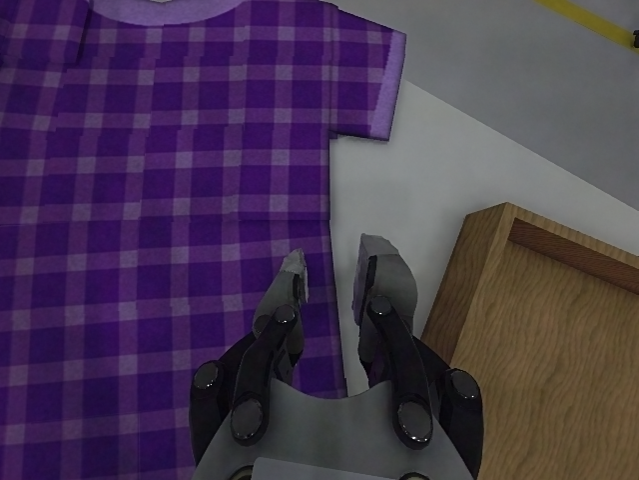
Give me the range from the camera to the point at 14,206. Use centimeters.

17.1cm

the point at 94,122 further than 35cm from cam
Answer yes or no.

no

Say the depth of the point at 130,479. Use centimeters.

15.1cm

